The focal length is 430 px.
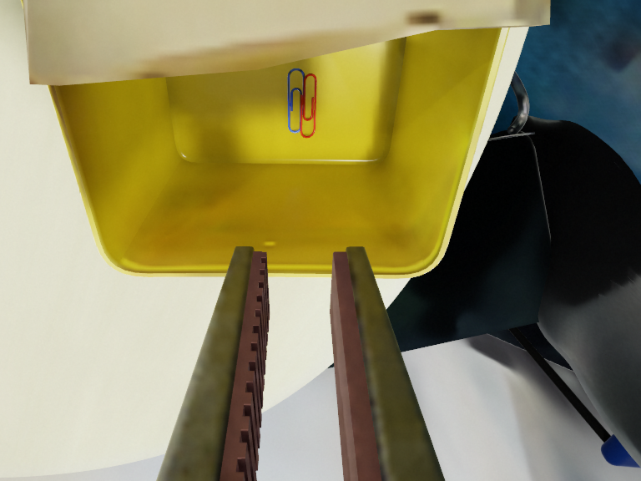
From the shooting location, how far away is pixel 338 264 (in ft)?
0.30

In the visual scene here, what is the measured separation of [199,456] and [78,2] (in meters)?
0.10

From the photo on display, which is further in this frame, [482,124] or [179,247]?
[179,247]

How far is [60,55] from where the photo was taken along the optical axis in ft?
0.34

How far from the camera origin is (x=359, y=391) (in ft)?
0.22

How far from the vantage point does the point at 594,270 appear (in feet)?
1.91

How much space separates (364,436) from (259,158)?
200mm

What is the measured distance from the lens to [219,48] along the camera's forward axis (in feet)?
0.33

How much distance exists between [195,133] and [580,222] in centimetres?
55.5

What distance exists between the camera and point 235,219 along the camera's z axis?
0.644ft

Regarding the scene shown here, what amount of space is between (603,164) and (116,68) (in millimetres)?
591

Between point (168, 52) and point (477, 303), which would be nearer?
point (168, 52)

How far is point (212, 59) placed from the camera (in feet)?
0.33

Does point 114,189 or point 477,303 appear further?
point 477,303

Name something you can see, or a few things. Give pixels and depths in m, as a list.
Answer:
- red paper clip (315, 84): 0.217 m

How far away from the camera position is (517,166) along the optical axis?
58.7cm

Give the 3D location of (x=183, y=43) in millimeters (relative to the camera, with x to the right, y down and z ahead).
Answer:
(-33, -47, 100)

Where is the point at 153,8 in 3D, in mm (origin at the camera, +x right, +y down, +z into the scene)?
(-39, -54, 99)
